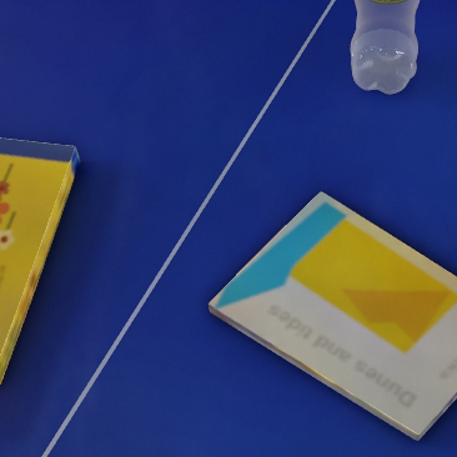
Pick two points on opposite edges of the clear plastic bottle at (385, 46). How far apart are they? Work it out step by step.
Actual size ≈ 6.1 cm
Opposite edges: (351, 46), (418, 47)
Size in pixels = √((418 − 351)² + (47 − 46)²) = 67 px
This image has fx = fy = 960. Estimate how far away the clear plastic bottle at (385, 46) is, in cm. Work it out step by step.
Distance = focal length × actual size / size in pixels = 960 × 6.1 / 67 = 87.4 cm
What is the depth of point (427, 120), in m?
0.88
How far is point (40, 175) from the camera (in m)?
0.82
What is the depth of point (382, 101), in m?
0.89
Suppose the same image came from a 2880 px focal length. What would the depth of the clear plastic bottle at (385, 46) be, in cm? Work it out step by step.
Distance = focal length × actual size / size in pixels = 2880 × 6.1 / 67 = 262.2 cm
